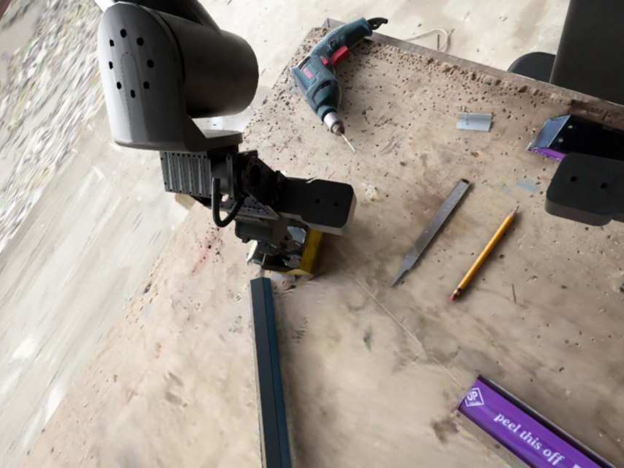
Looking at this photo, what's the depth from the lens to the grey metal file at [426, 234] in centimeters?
51.5 cm
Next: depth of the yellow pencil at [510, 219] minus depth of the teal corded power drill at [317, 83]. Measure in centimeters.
-14.3 cm
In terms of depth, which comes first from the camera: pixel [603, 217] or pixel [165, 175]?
pixel [603, 217]
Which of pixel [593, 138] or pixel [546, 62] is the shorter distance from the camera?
pixel [593, 138]
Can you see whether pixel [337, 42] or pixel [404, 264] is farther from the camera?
pixel [337, 42]
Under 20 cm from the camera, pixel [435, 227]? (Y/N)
N
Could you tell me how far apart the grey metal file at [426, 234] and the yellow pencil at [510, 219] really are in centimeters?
10.9 cm
